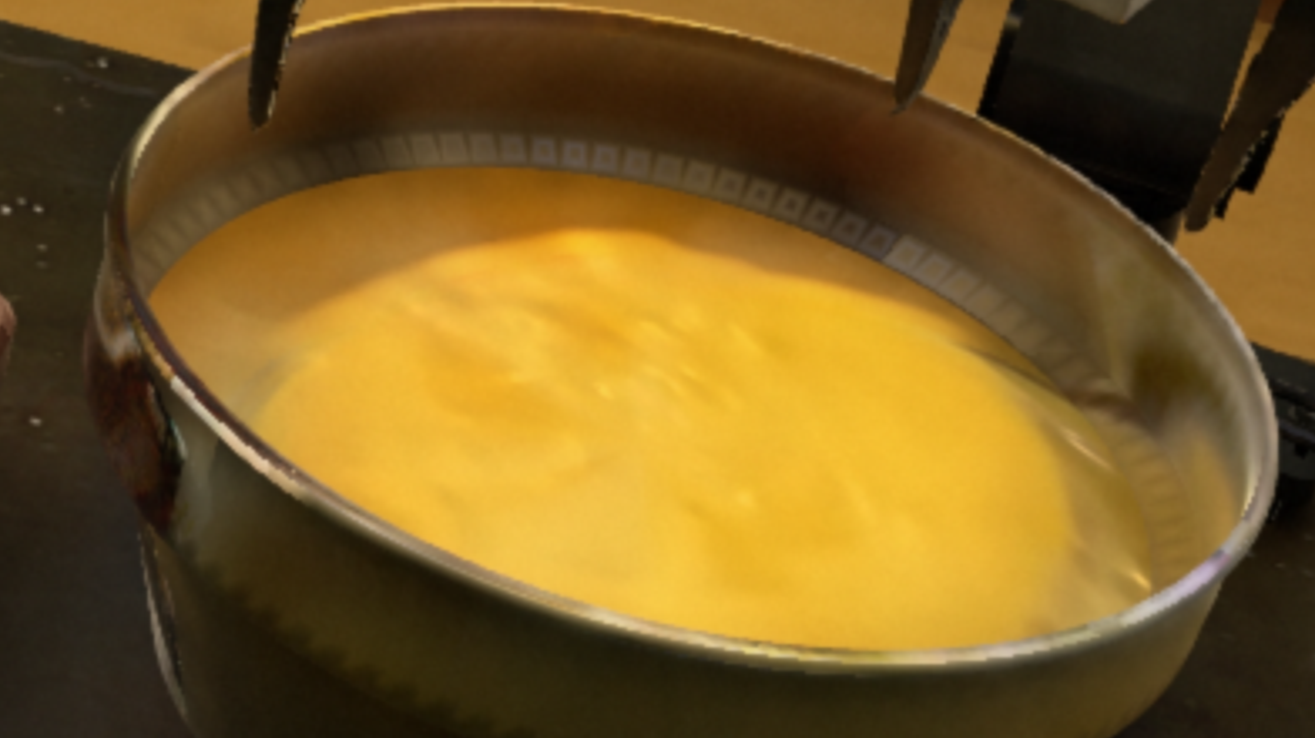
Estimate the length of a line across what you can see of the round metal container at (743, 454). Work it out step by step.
Actual size ≈ 27.9 cm
Opposite edges: (87, 397), (1217, 590)
Size in the image = √((1217 - 87)² + (590 - 397)²) = 1146 px
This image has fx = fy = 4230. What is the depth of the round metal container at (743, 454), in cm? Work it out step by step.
Distance from the camera = focal length · actual size / size in the image = 4230 · 27.9 / 1146 = 103.0 cm
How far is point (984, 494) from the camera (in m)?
1.131
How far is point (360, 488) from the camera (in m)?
1.084
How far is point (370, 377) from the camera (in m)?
1.130
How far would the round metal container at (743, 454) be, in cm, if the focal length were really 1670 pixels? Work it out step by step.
Distance from the camera = focal length · actual size / size in the image = 1670 · 27.9 / 1146 = 40.7 cm
